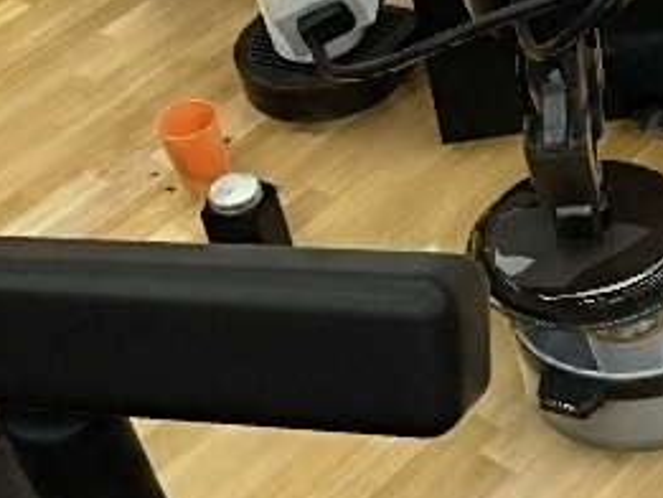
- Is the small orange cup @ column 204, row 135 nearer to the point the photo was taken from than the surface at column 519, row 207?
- nope
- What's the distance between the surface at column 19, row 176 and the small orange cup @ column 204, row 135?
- about 16.7 centimeters
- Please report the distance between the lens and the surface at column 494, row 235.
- about 75.2 centimeters
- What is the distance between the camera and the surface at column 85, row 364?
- about 28.4 centimeters
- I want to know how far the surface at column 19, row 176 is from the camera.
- about 105.7 centimeters
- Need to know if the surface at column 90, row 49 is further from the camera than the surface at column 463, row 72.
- yep
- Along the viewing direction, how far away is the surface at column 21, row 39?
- about 119.6 centimeters
